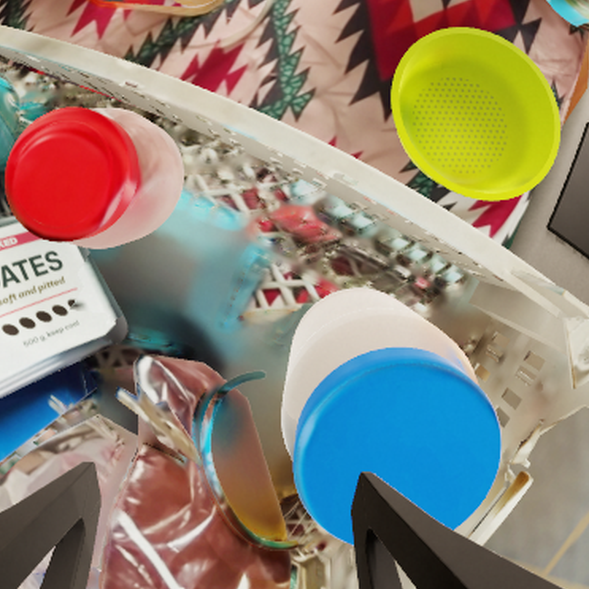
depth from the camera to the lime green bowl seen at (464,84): 12 inches
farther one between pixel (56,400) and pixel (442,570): pixel (56,400)
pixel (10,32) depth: 8 inches
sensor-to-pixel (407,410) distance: 6 inches
